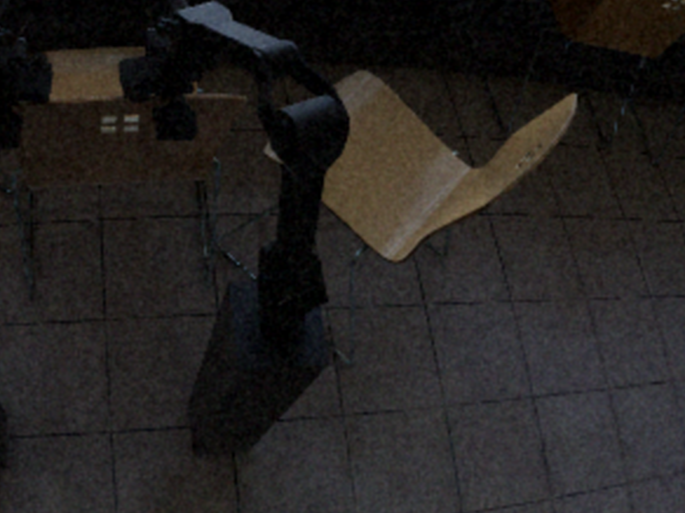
Which is closest to the camera between the spot at (x=275, y=3) and the wooden chair at (x=416, y=176)?
=> wooden chair at (x=416, y=176)
Would the spot at (x=418, y=8) be more than 10 ft from the camera in this shot? Reply YES or NO.
=> NO
How far is the spot at (x=496, y=242) from where the picture was taken (feet)? Roughly is fine.
=> 7
How far into the scene is the spot at (x=646, y=352), counting from the camera (feet)? Roughly is fine.
=> 7
Where along the depth axis is the spot at (x=536, y=366), counting from the camera (feet)? Roughly is fine.
=> 7
Say whether the spot at (x=292, y=190) sits closer to the lens than the spot at (x=425, y=420) does. Reply YES or NO.
=> YES
